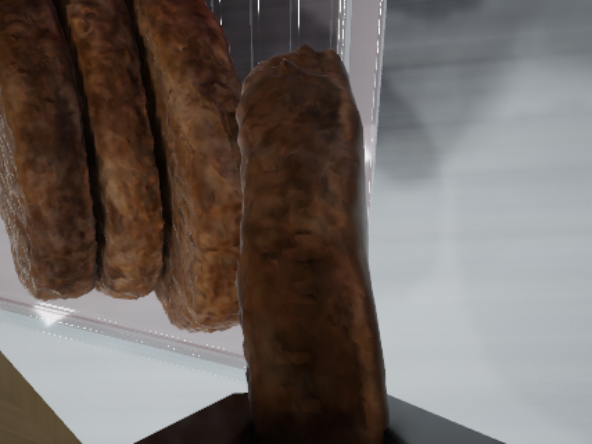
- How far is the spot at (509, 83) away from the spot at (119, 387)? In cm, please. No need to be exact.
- 19 centimeters
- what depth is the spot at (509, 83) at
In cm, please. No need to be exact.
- 20 centimeters
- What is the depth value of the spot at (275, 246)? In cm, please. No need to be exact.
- 8 centimeters
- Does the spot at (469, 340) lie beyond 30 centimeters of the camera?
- no
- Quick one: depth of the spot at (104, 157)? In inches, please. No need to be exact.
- 7 inches
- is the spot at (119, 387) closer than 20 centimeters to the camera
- no
